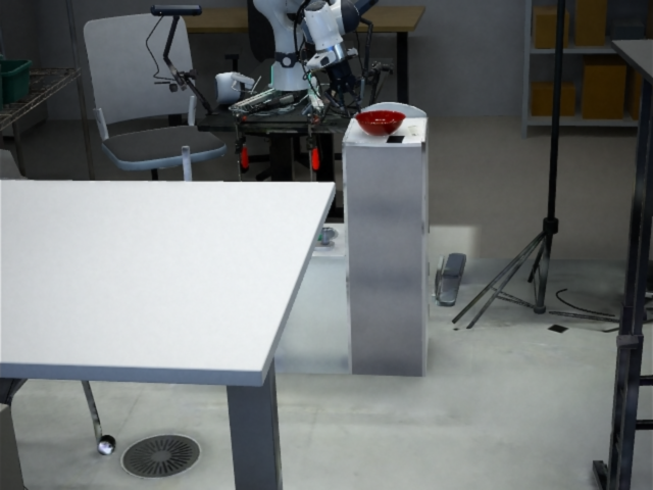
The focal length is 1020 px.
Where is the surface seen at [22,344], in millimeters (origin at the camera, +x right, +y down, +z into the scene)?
(-410, 134, 1381)

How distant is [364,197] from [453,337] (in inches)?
29.40

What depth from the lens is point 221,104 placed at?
395.0 centimetres

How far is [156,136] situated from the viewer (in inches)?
173.48

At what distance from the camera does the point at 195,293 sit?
1.52m

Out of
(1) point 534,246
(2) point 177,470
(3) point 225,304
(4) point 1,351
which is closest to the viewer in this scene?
(4) point 1,351

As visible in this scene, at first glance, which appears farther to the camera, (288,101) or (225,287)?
(288,101)

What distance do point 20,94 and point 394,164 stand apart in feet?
5.75

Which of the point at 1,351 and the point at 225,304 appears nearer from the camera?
the point at 1,351

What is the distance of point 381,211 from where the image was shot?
3.21m

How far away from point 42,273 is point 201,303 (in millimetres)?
300

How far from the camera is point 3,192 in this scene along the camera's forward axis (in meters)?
2.00

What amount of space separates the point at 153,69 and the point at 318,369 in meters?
1.75

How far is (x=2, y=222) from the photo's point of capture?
6.044 ft

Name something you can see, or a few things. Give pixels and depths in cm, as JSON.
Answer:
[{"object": "red bowl", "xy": [378, 120], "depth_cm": 326.9}]

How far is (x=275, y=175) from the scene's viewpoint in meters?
3.76

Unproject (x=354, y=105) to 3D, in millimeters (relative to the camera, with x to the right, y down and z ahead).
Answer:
(106, -527, 3867)

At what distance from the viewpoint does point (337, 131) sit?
3.58 meters
